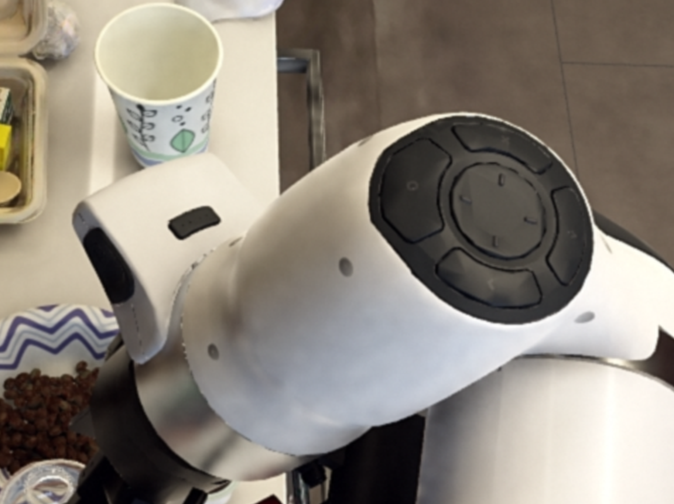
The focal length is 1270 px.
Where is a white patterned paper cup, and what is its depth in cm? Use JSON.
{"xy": [181, 68], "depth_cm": 96.3}
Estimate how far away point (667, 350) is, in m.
0.442
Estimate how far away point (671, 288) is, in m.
0.455
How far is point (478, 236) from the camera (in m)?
0.368
